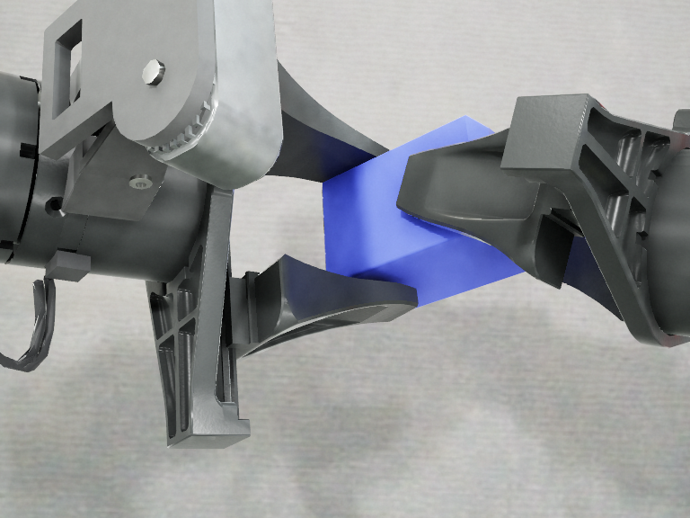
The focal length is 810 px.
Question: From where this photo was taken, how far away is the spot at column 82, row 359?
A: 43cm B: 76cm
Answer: A

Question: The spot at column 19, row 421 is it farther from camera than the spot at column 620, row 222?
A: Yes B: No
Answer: A

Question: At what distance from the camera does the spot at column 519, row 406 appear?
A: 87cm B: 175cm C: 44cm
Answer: C

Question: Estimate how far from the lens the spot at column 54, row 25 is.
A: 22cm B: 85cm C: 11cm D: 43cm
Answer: A

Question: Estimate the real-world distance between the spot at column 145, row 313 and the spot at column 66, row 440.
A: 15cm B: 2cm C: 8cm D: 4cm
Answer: C

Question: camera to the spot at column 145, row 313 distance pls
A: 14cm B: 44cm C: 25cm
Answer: B

